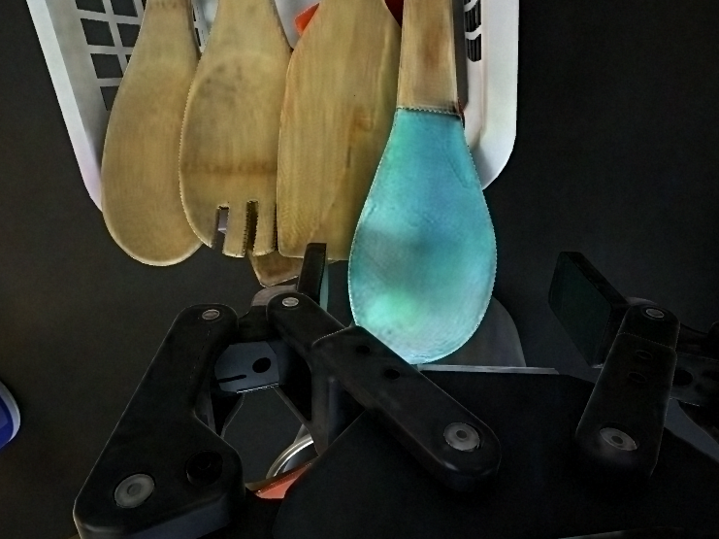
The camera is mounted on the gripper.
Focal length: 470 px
The teal utensil near <450, 268>: more than 20 centimetres from the lens or not? Answer: no
Pixel <224, 296>: more than 30 centimetres from the lens or not? Answer: yes
Pixel <331, 28>: more than 30 centimetres from the lens or not? Answer: no
Pixel <148, 287>: more than 20 centimetres from the lens or not? Answer: yes
